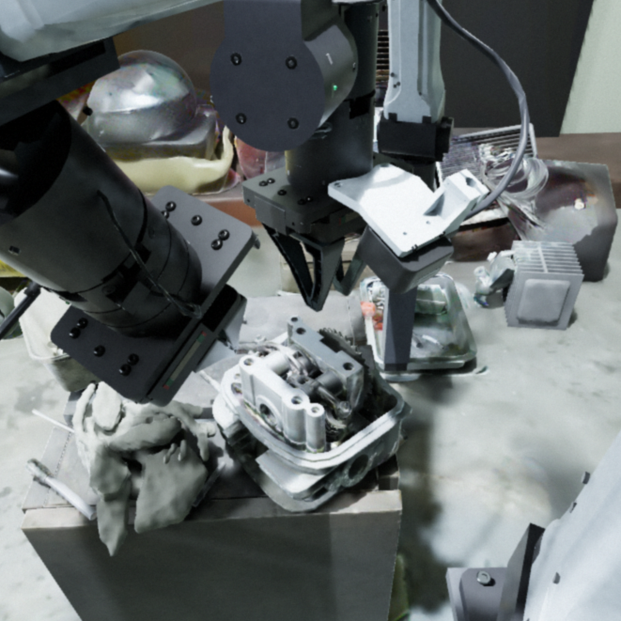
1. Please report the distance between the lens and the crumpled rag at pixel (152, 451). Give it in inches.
18.8 inches
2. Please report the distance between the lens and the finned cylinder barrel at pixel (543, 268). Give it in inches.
41.2 inches
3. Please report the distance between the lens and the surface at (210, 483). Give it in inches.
18.9 inches
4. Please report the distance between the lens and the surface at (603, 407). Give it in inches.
37.8 inches
